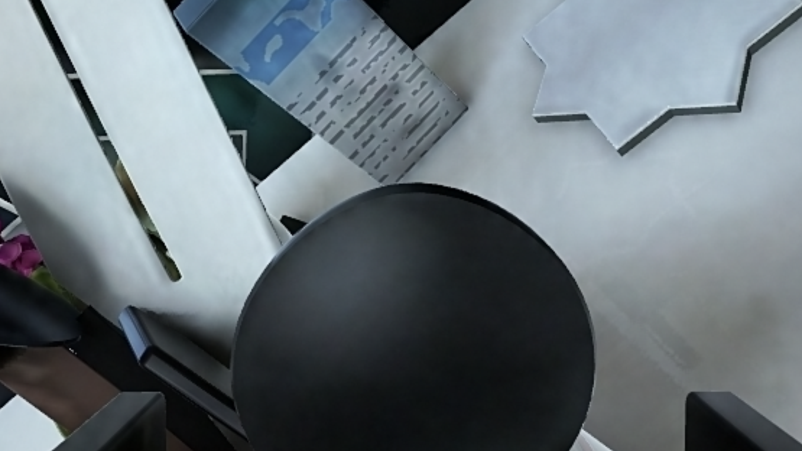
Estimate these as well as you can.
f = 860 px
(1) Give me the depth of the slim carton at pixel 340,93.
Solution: I'd estimate 445 millimeters.
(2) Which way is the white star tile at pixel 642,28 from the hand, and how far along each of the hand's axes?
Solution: 118 millimeters to the right, 113 millimeters up and 289 millimeters forward from the fingertips.
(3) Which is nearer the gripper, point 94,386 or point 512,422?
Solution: Point 512,422 is nearest.
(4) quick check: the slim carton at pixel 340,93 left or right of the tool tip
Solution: Left, as far as I can tell.
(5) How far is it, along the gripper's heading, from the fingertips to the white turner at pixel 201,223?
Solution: 100 millimeters.
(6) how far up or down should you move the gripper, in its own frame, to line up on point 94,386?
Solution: The up/down offset of point 94,386 from the tool axis, in the gripper frame, is 19 millimeters down.
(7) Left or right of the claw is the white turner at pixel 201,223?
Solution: left
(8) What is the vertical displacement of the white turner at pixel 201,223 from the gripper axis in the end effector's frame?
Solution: 29 millimeters up relative to the gripper axis.
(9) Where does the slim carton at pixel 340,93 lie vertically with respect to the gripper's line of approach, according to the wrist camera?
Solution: Go 81 millimeters up.
